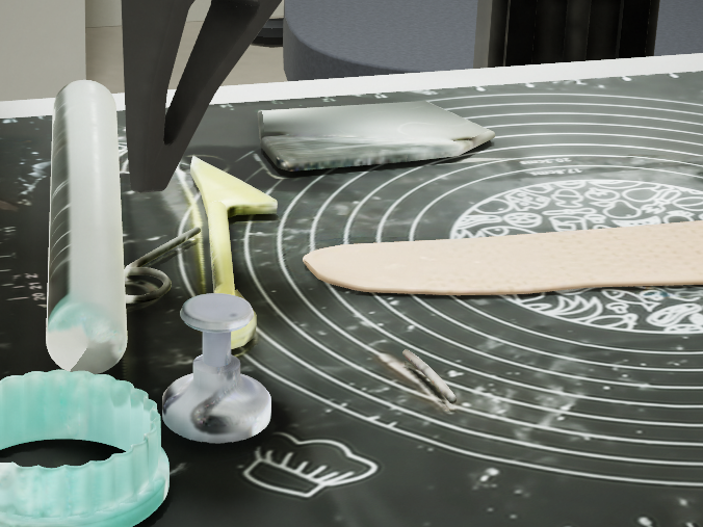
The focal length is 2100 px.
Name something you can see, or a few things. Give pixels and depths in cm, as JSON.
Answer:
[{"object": "whitish rolling pin", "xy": [76, 187], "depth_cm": 78.9}, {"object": "flat silver-grey sheet", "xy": [360, 135], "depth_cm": 90.9}, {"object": "lilac plunger cutter", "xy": [219, 400], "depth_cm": 67.2}, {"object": "teal scalloped cutter", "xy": [121, 504], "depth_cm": 62.1}, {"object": "beige textured strip", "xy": [591, 254], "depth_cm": 81.5}]

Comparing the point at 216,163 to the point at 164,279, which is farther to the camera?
the point at 216,163

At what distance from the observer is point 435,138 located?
0.910 metres

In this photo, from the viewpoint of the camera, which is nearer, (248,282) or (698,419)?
(698,419)

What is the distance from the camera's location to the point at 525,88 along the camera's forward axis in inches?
39.16

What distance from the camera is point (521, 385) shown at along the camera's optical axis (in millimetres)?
722

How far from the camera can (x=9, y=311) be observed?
2.484 ft

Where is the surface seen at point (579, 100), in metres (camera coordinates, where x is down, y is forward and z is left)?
(-0.076, 0.983, -0.107)

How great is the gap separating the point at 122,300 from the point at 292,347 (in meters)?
0.064

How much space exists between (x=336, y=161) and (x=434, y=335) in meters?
0.153

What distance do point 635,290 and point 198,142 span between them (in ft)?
0.722

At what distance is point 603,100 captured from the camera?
98.5cm

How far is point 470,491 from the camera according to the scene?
65.6cm

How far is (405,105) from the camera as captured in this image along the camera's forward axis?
0.951m

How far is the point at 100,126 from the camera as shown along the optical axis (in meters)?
0.851

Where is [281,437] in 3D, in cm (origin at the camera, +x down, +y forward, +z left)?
(5.6, 68.2, 2.3)

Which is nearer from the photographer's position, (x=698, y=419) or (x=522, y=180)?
(x=698, y=419)

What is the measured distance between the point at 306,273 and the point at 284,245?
2.7 cm
